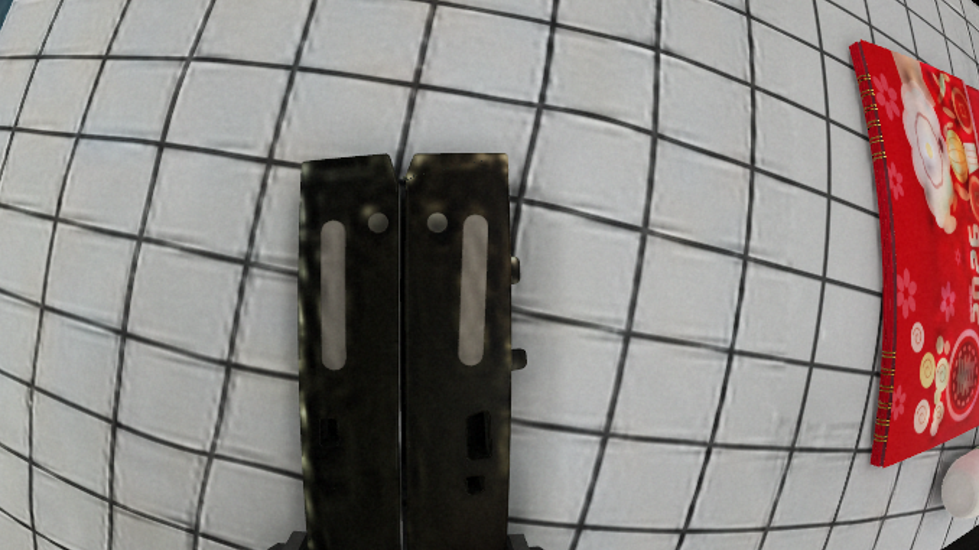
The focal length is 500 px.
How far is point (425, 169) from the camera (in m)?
0.147
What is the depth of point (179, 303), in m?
0.169
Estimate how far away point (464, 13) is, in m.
0.176
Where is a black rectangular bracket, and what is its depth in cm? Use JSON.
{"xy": [451, 378], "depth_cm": 14.3}
